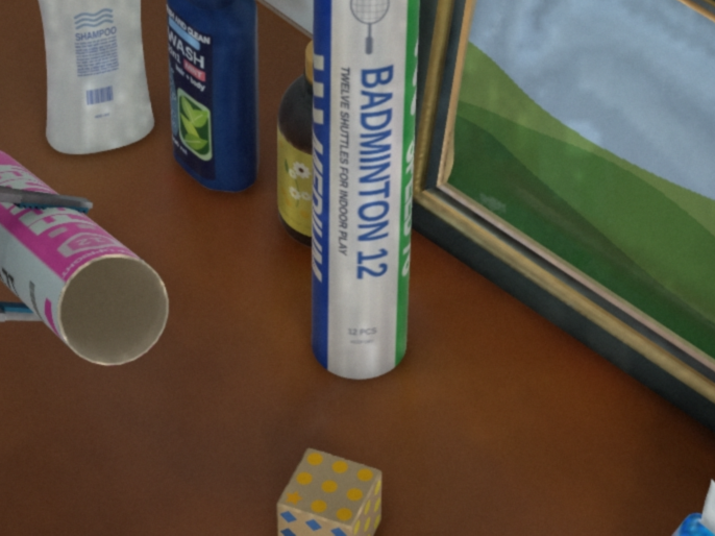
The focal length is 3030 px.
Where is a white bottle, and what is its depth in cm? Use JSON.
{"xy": [83, 90], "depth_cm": 226.9}
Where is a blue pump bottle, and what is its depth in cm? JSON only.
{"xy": [227, 74], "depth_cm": 220.0}
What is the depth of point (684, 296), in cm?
212.1
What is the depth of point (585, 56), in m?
2.089
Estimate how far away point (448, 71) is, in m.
2.181
